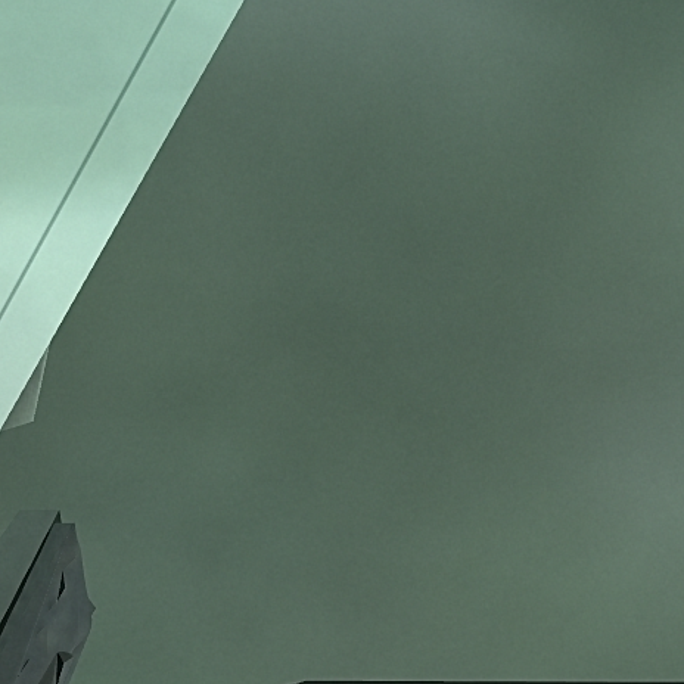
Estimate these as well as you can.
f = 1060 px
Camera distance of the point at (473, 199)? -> 1003 mm.
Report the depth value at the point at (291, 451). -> 1096 mm.
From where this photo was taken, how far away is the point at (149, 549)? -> 1122 mm.
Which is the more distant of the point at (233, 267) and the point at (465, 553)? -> The point at (465, 553).
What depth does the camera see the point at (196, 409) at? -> 1058 mm.
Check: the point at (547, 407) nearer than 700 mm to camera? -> No.
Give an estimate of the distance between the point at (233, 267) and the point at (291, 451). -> 212 mm.
